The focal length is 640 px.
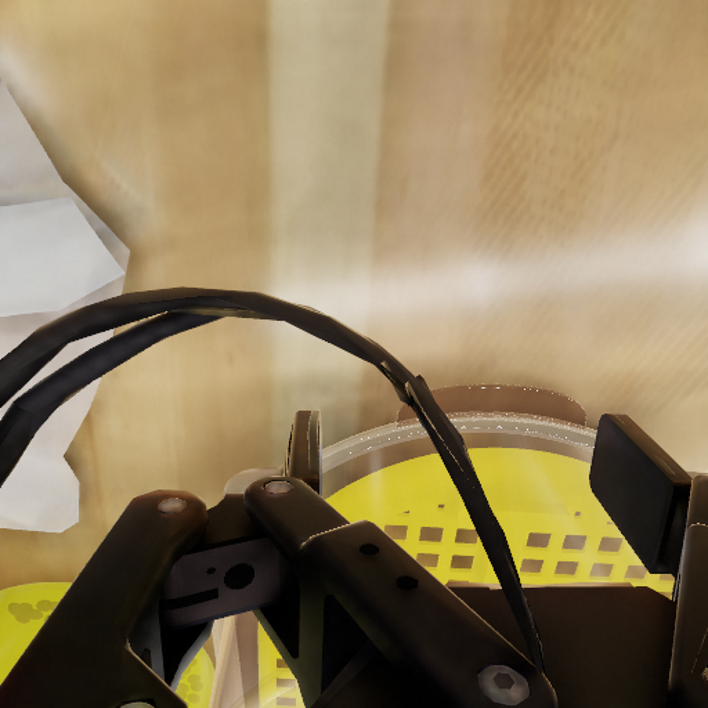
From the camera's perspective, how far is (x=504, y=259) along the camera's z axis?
165 millimetres

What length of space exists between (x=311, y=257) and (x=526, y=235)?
5.5cm

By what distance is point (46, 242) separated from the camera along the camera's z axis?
0.150 m

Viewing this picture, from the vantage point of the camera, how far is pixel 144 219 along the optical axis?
0.528ft

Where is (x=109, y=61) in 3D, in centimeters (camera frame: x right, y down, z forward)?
(-5.5, -6.6, 14.4)

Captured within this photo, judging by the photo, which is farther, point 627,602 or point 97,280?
point 97,280

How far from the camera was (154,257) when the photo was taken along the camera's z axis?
166 mm

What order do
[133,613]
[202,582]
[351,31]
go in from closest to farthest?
[133,613] → [202,582] → [351,31]

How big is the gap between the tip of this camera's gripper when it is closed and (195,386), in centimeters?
7.5

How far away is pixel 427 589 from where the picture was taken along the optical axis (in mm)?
83

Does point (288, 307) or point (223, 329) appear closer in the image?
point (288, 307)

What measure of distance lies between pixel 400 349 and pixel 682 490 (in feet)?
0.257

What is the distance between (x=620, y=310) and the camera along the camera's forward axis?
0.561 feet

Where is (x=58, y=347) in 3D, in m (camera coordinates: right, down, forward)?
(-0.046, -0.001, 0.098)

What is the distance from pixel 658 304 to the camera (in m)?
0.170

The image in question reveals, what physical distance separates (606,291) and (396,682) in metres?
0.123

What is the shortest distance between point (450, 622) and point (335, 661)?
0.095 ft

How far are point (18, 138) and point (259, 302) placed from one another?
96mm

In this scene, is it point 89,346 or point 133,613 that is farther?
point 89,346

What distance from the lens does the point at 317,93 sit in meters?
0.146

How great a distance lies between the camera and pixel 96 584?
0.090 m

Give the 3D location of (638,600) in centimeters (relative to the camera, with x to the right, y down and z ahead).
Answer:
(4.1, 3.6, 9.3)

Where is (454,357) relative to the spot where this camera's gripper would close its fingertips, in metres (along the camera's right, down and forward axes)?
(0.001, -0.021, 0.007)

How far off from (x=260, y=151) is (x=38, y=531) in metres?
0.149

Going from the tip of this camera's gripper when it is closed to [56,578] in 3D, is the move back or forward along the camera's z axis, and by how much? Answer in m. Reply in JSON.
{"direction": "forward", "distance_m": 0.052}

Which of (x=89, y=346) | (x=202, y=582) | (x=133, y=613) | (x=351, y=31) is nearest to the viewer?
(x=133, y=613)

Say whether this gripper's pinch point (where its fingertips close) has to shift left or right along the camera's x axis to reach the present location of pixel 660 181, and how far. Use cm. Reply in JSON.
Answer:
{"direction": "right", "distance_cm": 4.7}
